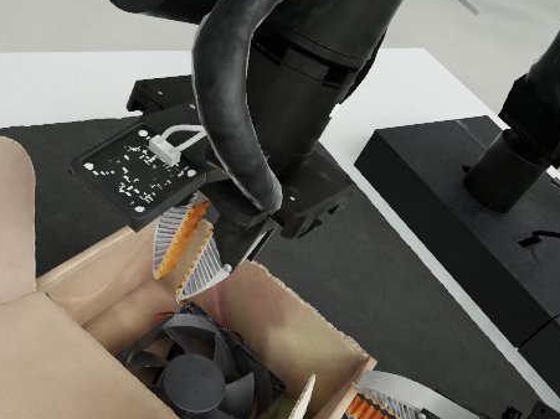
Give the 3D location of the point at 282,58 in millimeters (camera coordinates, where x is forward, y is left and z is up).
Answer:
(253, -1, 62)

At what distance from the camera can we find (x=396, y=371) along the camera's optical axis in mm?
499

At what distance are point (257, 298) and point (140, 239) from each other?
88 mm

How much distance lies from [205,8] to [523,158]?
50.2 centimetres

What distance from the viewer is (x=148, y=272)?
455 mm

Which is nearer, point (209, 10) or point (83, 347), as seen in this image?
point (209, 10)

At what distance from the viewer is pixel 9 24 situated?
1.869 m

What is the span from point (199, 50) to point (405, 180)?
532 millimetres

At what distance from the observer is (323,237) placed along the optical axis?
0.580 metres

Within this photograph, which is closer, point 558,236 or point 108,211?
point 108,211

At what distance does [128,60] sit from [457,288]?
17.11 inches

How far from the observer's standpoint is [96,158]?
0.225 meters

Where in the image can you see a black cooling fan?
(205, 388)

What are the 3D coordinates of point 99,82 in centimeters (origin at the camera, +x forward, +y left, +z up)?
(63.3, 18.7, 13.2)

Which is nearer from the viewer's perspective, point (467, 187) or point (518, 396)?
point (518, 396)

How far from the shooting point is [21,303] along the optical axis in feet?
1.005

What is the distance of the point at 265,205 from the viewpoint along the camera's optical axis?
0.558 feet

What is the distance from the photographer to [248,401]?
0.406 metres
